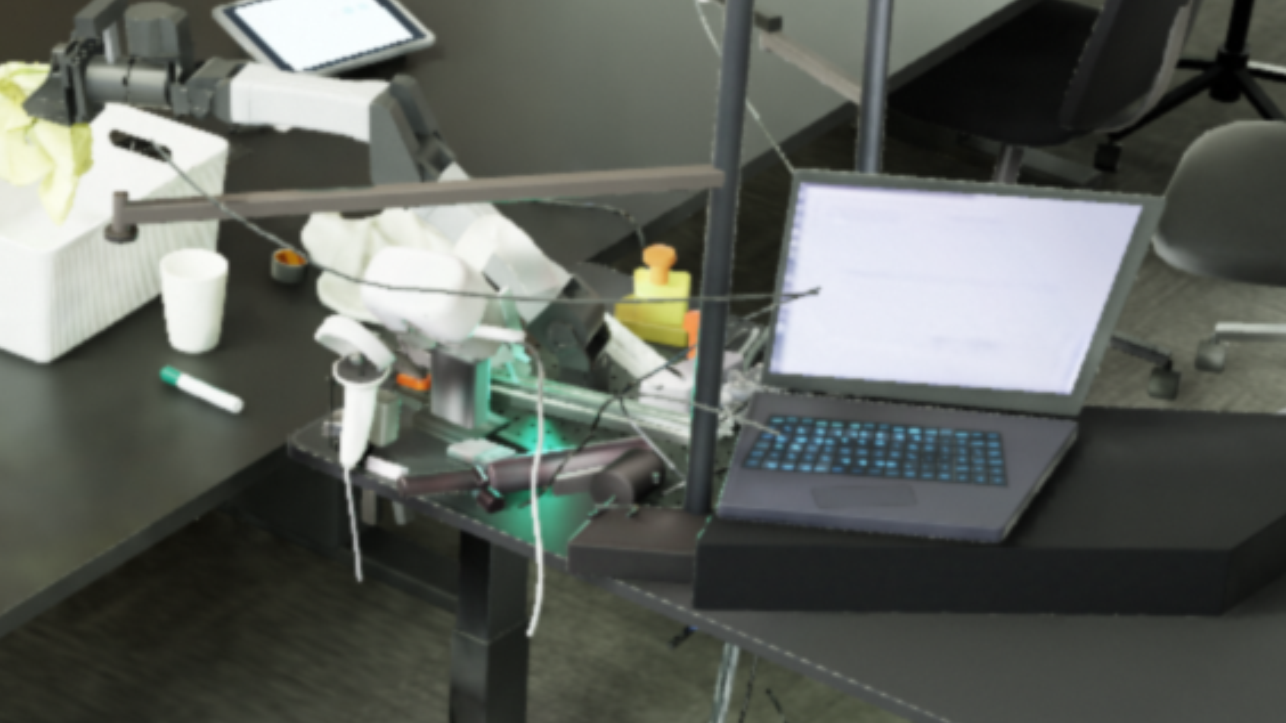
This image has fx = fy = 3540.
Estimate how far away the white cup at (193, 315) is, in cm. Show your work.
Real size ≈ 12.9 cm
Edges: (193, 249), (193, 353)
Apparent size = 353 − 249 = 104 px
Distance = focal length × real size / apparent size = 3540 × 12.9 / 104 = 439.1 cm
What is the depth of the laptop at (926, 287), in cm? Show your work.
Real size ≈ 38.9 cm
Edges: (777, 273), (1123, 307)
Apparent size = √((1123 − 777)² + (307 − 273)²) = 348 px
Distance = focal length × real size / apparent size = 3540 × 38.9 / 348 = 395.7 cm
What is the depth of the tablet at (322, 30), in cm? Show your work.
Real size ≈ 24.6 cm
Edges: (239, 53), (403, 9)
Apparent size = √((403 − 239)² + (53 − 9)²) = 170 px
Distance = focal length × real size / apparent size = 3540 × 24.6 / 170 = 512.3 cm
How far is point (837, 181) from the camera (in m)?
3.926
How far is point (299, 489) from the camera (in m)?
5.250
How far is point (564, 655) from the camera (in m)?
5.120
